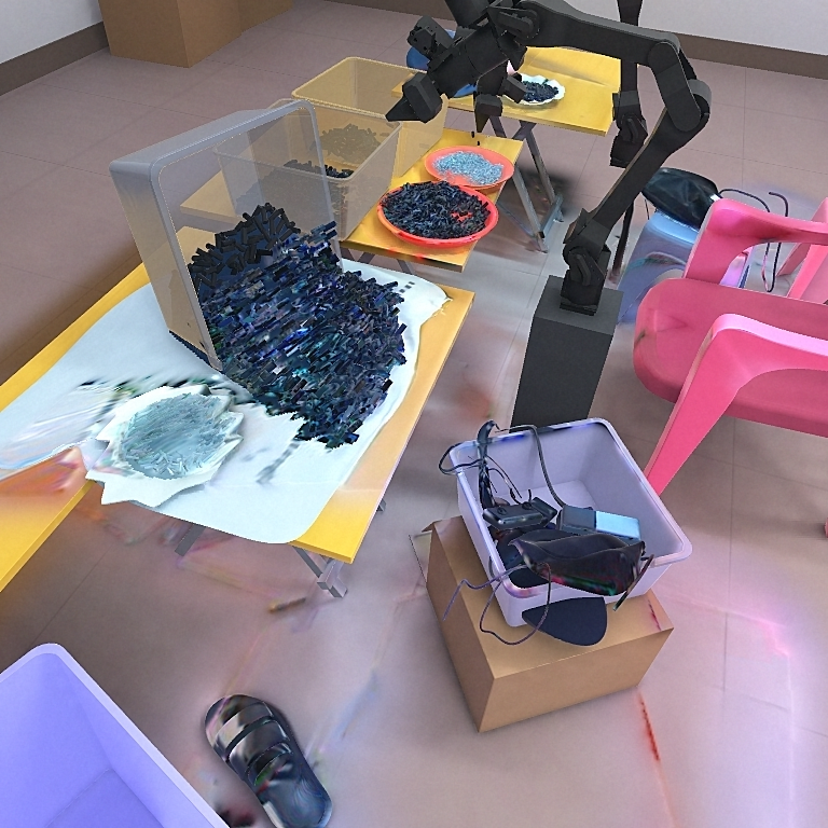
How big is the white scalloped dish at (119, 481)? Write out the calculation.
True size ≈ 20.0 cm
Opposite edges: (89, 479), (228, 411)
Apparent size = √((228 - 89)² + (479 - 411)²) = 155 px
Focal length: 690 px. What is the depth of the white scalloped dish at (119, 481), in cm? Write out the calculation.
Depth = focal length × true size / apparent size = 690 × 20.0 / 155 = 89.0 cm
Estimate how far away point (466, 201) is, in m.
1.449
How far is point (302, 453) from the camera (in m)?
0.951
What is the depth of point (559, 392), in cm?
130.2
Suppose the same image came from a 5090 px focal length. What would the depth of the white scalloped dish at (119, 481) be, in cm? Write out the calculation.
Depth = focal length × true size / apparent size = 5090 × 20.0 / 155 = 656.8 cm
